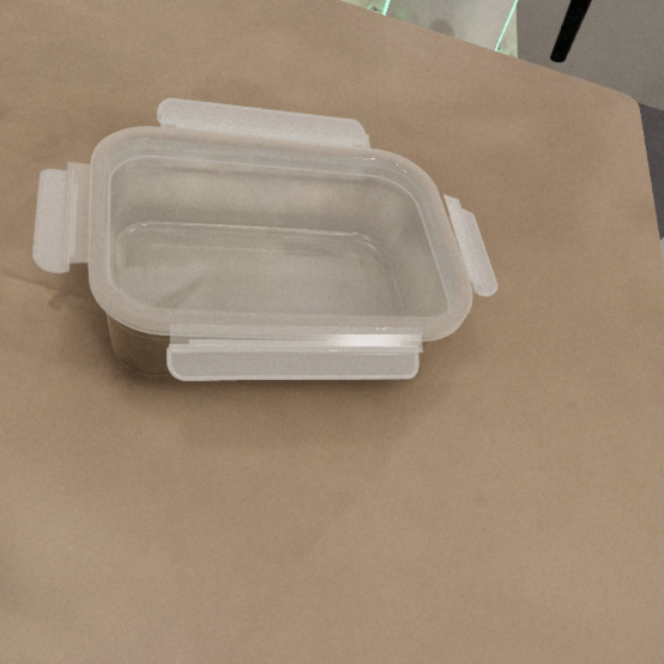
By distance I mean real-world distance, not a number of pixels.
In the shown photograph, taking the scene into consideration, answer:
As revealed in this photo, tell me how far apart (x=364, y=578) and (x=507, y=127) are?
0.403 metres

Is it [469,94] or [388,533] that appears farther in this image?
[469,94]

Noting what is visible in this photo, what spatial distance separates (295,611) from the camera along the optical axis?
0.996 ft

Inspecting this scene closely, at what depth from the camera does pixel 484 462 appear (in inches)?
14.85

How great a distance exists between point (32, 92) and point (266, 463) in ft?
1.008

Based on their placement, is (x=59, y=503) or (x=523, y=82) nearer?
(x=59, y=503)

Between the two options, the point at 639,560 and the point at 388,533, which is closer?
the point at 388,533

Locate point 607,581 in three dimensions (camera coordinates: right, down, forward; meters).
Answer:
(0.138, 0.126, 0.350)

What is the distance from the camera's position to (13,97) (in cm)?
46.6

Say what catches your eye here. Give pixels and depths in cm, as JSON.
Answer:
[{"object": "clear plastic lid", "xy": [239, 257], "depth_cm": 34.3}]

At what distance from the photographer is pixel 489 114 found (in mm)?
590

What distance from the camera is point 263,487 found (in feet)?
1.105

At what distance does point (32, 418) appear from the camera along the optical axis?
33.0 cm

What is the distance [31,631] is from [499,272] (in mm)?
345

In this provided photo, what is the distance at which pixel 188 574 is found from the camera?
0.992 feet

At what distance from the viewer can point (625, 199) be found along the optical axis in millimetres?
561

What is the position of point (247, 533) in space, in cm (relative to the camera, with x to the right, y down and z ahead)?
(-3.9, 9.4, 32.0)

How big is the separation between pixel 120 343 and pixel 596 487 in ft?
0.865
